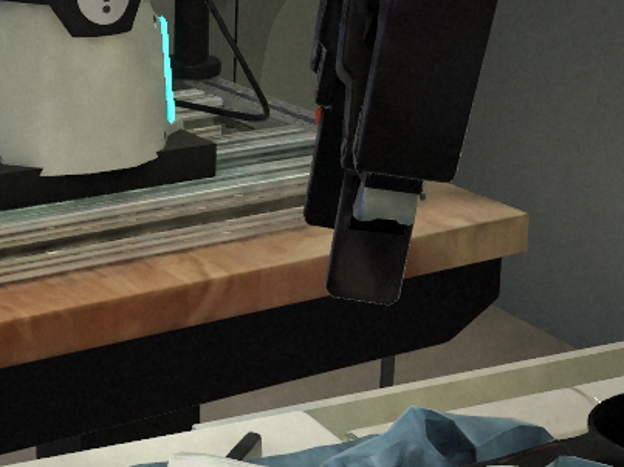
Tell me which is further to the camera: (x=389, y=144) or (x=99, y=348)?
(x=99, y=348)

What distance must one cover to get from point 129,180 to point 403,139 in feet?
2.132

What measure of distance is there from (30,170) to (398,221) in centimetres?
59.8

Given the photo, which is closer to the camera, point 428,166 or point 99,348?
point 428,166

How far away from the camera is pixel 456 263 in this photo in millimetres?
1172

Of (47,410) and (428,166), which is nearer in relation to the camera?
(428,166)

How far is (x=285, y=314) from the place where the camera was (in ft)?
3.620

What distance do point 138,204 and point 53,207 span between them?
0.053 metres

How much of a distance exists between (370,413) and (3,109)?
304 millimetres

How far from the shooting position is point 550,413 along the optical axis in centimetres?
76.9

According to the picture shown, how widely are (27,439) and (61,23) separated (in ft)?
0.819

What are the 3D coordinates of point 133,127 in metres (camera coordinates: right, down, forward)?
(-0.111, -0.066, 1.067)

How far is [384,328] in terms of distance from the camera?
1.160 metres

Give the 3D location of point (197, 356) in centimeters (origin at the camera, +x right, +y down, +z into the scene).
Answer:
(-7.1, 7.7, 106.7)

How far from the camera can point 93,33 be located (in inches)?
40.64

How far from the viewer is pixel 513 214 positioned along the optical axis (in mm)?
1200

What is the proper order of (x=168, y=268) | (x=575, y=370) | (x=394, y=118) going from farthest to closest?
1. (x=168, y=268)
2. (x=575, y=370)
3. (x=394, y=118)

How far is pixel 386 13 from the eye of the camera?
0.435 metres

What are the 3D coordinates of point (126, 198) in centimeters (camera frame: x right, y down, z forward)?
(-11.6, -2.2, 106.7)

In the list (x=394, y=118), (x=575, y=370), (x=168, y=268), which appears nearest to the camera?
(x=394, y=118)

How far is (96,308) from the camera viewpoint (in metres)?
1.001

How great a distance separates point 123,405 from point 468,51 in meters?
0.640

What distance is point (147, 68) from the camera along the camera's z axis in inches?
42.48
